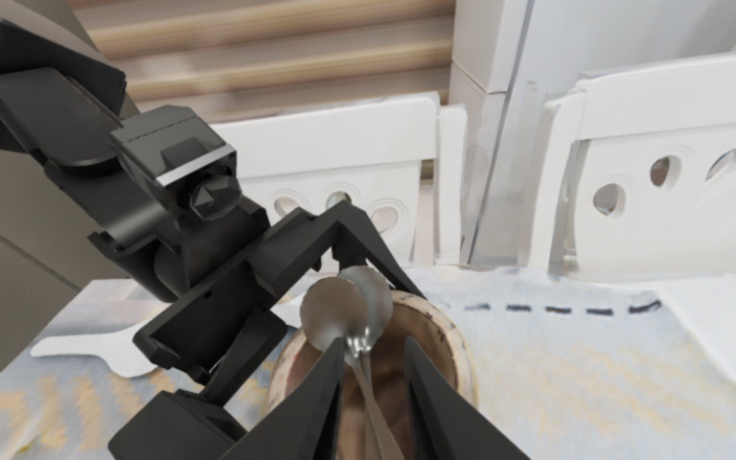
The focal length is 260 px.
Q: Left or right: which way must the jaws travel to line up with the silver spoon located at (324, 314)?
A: Left
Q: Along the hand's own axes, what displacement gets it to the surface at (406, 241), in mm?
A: Right: 47 millimeters, down: 56 millimeters, forward: 241 millimeters
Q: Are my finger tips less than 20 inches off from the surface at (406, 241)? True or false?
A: True
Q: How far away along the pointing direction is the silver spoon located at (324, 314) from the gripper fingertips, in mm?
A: About 30 millimeters
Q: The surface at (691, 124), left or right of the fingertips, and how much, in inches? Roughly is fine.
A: Right: 13 inches
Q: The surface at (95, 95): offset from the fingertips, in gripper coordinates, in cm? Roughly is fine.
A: Left: 27 centimeters, up: 12 centimeters, forward: 20 centimeters
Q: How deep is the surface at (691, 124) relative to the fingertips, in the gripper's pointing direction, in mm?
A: About 222 millimeters
